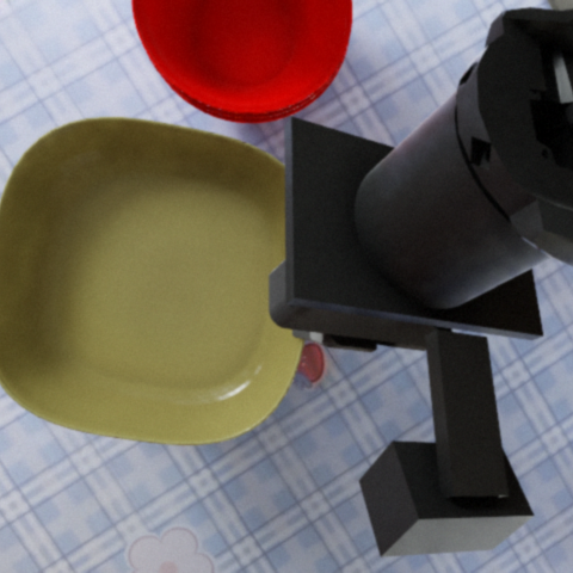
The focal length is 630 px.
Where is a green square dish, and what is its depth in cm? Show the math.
Location: (79, 230)
Opposite edges: (126, 439), (171, 124)
Span in the image = √((171 - 126)² + (439 - 124)²) = 318 px
Physical span ≈ 14.8 cm
Distance from the camera = focal length × physical span / span in the image = 630 × 14.8 / 318 = 29.3 cm
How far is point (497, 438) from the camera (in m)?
0.19
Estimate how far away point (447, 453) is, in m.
0.18
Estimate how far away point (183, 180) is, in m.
0.32
